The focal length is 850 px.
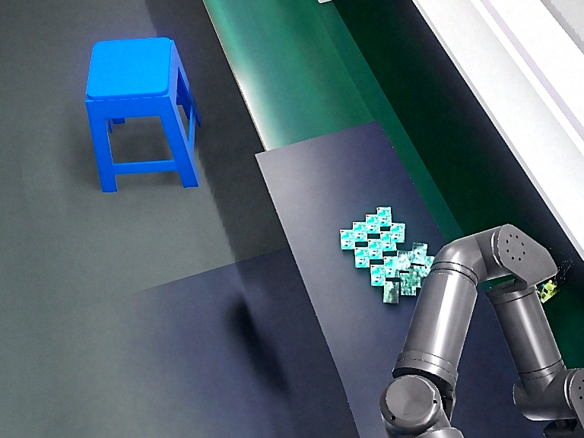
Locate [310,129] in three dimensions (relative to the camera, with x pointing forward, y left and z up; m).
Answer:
(2.316, -0.051, 0.242)

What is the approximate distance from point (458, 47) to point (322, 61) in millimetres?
730

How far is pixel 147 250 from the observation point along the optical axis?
118.97 inches

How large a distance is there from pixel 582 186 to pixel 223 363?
4.887 ft

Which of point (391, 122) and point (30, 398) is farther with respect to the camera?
point (30, 398)

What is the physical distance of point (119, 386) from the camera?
2.706m

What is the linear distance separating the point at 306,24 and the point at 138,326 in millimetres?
1123

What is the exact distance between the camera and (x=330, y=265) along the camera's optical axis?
2.043m

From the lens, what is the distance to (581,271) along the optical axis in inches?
78.79

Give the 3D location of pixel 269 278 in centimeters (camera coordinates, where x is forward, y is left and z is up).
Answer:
(292.2, 7.7, -20.4)

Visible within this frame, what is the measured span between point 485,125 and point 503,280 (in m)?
0.495

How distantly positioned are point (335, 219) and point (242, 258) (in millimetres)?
910

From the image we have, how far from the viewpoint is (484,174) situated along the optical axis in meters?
2.193

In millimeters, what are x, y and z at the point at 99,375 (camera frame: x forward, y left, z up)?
(2735, 617, -500)

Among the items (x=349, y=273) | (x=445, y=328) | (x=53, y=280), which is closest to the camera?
(x=445, y=328)

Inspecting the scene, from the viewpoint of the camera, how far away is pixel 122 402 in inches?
105.21

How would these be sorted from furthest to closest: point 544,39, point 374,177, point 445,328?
point 374,177, point 445,328, point 544,39

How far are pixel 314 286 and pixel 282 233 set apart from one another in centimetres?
103.4

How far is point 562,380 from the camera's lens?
4.406 feet

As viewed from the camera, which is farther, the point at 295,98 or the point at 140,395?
the point at 140,395

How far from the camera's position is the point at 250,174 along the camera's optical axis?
320.9 cm

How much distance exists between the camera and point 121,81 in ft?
9.487

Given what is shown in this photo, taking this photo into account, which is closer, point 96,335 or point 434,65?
point 434,65
